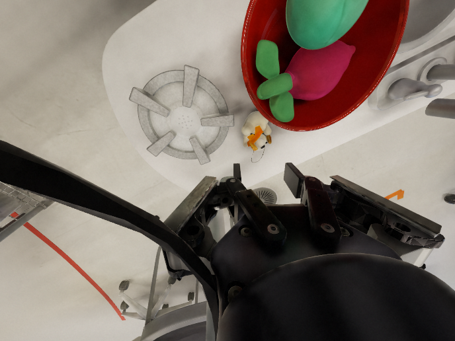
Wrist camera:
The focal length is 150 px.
* **finger alignment to the tap knob at <414, 89>:** 21.4 cm to the right / 8.8 cm up
* **finger alignment to the spot at <443, 16>:** 26.2 cm to the right / 18.4 cm up
* **finger alignment to the spot at <239, 14>:** 2.5 cm to the left / 17.1 cm up
